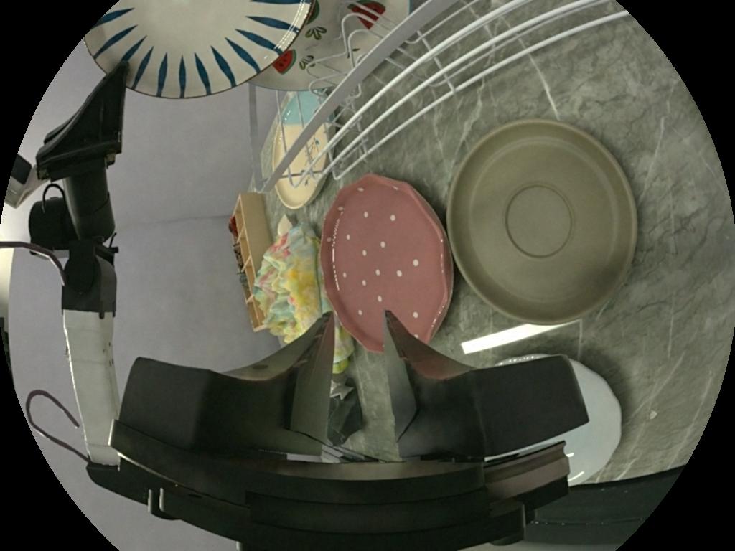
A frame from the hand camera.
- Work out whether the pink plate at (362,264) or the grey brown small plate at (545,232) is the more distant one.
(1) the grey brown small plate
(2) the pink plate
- (2) the pink plate
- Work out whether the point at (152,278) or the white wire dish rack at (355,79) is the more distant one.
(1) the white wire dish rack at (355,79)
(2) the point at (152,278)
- (2) the point at (152,278)
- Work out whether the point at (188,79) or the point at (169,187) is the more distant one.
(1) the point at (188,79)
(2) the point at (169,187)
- (2) the point at (169,187)
